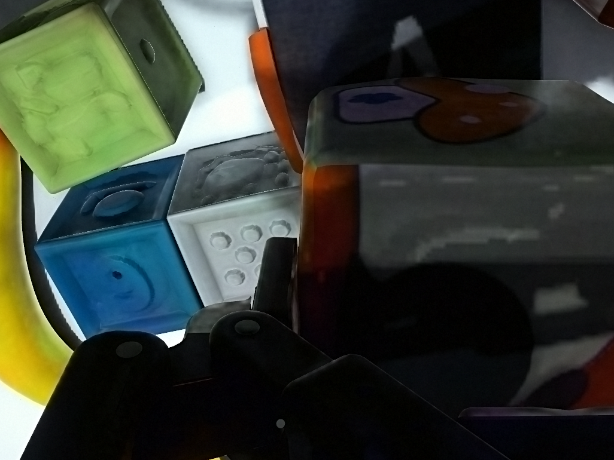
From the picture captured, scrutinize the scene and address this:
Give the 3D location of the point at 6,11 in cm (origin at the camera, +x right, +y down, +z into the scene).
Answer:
(-44.3, -32.3, 99.4)

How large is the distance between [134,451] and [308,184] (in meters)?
0.054

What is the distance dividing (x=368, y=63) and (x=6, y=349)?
228 millimetres

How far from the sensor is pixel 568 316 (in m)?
0.128

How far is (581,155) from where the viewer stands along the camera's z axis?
11.9 cm

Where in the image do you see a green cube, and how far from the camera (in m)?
[95,40], 0.217 m

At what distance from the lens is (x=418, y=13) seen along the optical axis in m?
0.181

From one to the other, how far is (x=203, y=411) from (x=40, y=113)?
0.161 metres

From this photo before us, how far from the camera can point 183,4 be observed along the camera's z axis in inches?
10.30

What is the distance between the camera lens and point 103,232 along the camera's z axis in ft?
0.846

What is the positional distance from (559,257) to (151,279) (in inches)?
7.41

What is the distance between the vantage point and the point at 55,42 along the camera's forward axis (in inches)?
8.55

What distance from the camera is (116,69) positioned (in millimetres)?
221

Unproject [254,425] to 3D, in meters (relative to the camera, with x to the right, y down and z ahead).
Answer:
(-0.009, 0.032, 0.112)

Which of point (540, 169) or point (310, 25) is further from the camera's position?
point (310, 25)

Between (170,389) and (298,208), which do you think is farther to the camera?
(298,208)

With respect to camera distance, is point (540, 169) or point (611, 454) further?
point (540, 169)

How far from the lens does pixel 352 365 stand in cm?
9.3
